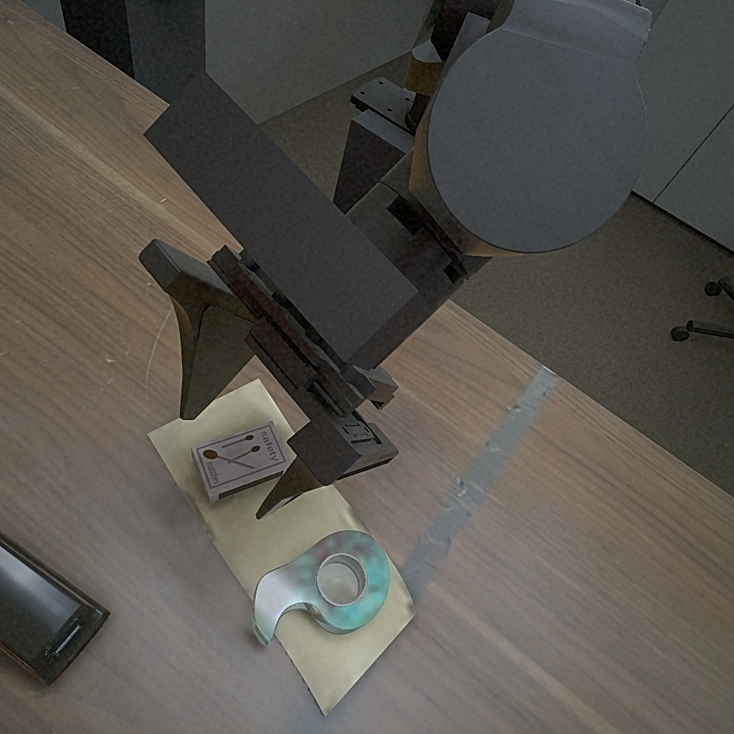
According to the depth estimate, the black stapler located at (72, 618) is 25 centimetres from the camera.
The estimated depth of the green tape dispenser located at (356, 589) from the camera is 32 centimetres.
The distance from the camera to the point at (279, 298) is 20 centimetres.
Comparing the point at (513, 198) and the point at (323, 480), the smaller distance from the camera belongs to the point at (513, 198).
